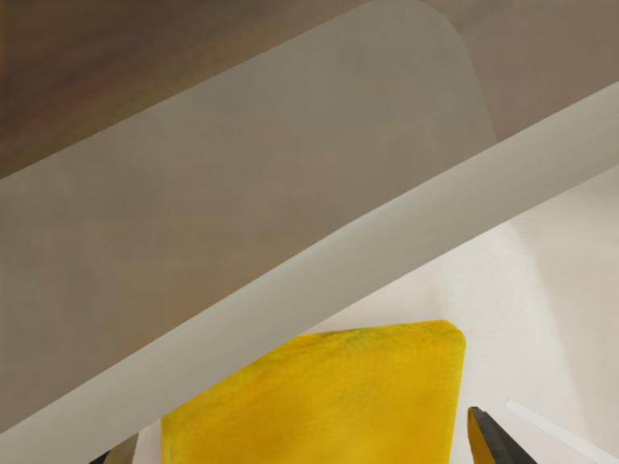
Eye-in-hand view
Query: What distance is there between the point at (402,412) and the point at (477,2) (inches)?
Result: 4.8 in
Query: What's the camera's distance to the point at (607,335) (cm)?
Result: 19.8 cm
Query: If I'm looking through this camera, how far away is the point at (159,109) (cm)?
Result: 16.6 cm
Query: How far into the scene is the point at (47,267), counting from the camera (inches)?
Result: 6.3 in
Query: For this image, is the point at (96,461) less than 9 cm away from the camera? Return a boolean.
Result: false
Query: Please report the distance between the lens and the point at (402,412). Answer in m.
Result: 0.156 m
